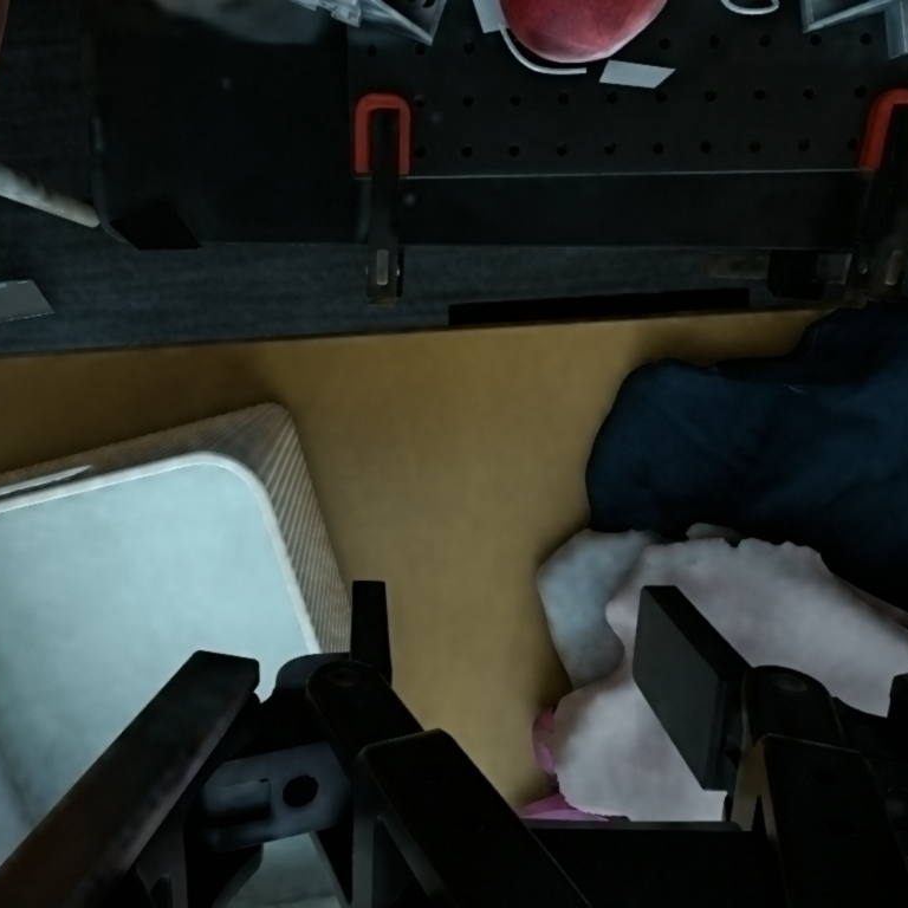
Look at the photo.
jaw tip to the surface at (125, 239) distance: 0.369 metres.
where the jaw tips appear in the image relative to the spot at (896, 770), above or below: Above.
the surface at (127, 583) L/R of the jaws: Left.
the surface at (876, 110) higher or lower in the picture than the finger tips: Higher.
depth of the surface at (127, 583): 0.524 metres.
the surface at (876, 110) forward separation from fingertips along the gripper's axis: 0.279 metres.
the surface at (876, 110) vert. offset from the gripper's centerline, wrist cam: Up 0.147 metres.
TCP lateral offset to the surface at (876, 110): Right 0.229 metres.
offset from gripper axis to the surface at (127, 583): Left 0.188 metres / down 0.135 metres.
